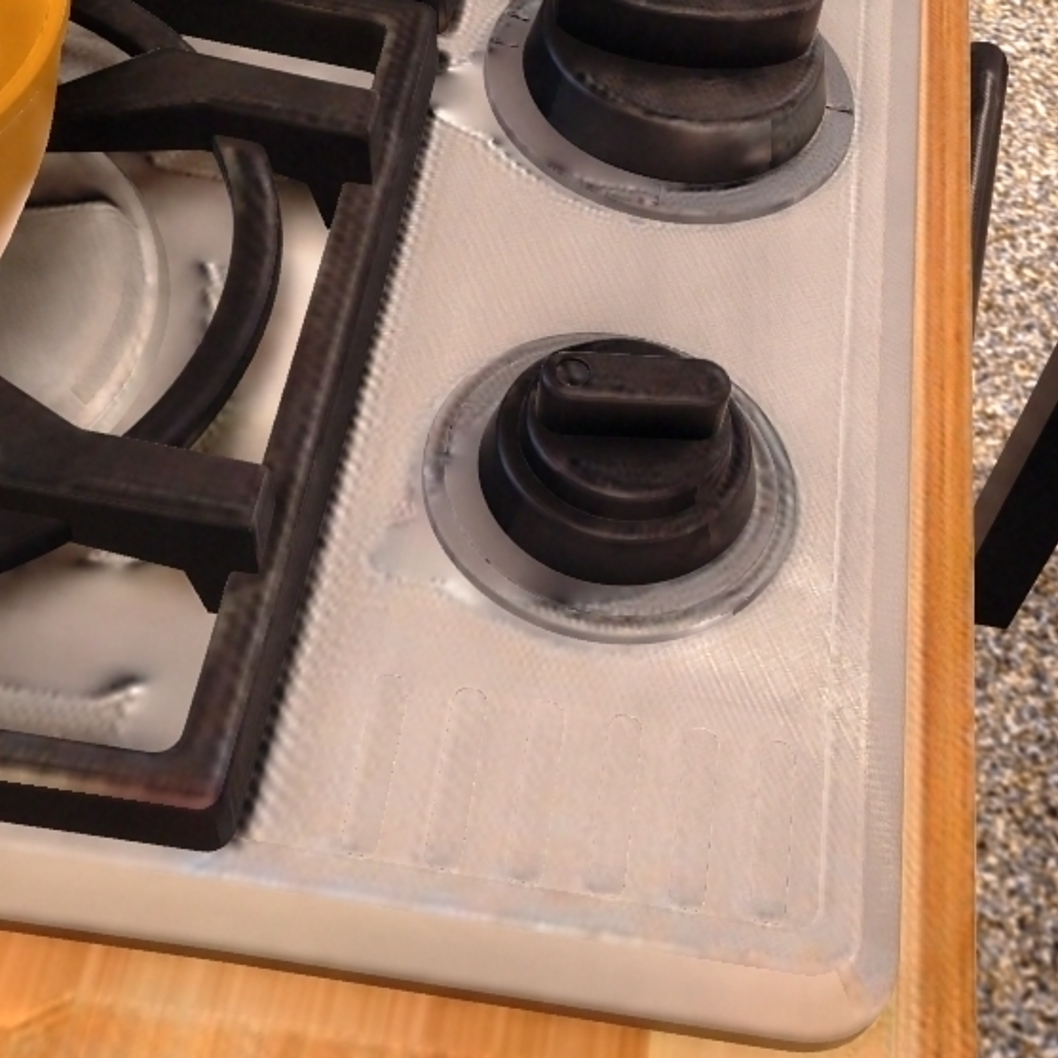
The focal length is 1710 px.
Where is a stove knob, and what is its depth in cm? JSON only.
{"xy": [599, 416], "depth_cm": 20.9}
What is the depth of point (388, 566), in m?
0.213
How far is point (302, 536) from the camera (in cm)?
20.7
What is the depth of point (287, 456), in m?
0.208
